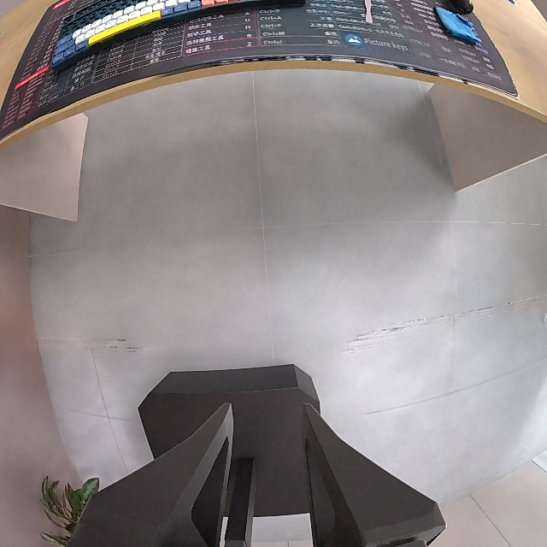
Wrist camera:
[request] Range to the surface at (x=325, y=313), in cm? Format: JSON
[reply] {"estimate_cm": 100.7}
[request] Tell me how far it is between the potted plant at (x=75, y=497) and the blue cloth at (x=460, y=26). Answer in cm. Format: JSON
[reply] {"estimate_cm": 199.5}
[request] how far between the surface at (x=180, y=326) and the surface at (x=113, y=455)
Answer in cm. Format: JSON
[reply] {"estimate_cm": 87.0}
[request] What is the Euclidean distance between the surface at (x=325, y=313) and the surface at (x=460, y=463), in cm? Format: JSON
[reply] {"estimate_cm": 125.7}
